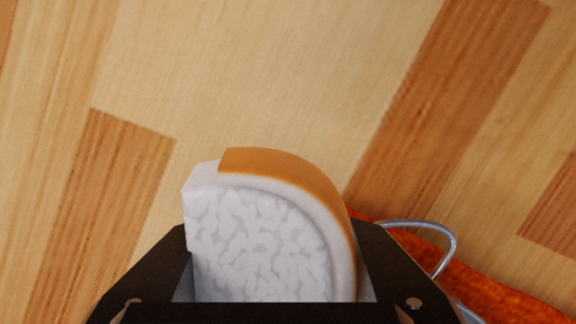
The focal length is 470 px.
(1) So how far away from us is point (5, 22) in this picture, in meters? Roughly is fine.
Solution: Roughly 0.16 meters from the viewpoint.
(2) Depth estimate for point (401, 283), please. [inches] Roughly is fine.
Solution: Roughly 3 inches from the viewpoint.
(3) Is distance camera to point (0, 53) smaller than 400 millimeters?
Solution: Yes
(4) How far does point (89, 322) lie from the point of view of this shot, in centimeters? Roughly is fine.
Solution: It's about 7 centimeters away.
